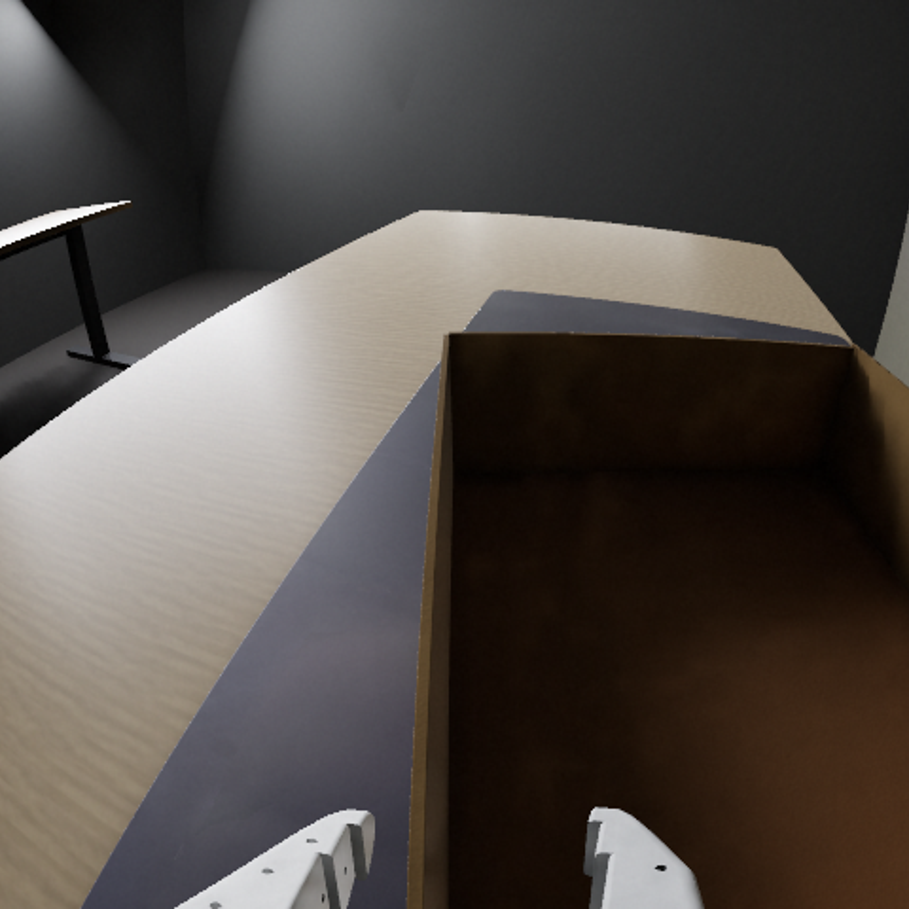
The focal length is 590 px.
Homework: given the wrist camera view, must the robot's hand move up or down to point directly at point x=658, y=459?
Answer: Up
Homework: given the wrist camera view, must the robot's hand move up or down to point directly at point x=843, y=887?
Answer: Down
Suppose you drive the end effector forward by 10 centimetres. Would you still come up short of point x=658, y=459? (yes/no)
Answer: Yes
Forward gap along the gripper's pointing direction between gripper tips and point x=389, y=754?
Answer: 10.7 centimetres
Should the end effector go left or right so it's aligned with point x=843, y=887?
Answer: Right
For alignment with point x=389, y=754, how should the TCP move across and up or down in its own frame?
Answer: Left: 3.3 centimetres and down: 4.5 centimetres
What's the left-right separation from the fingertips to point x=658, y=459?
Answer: Right: 10.2 centimetres
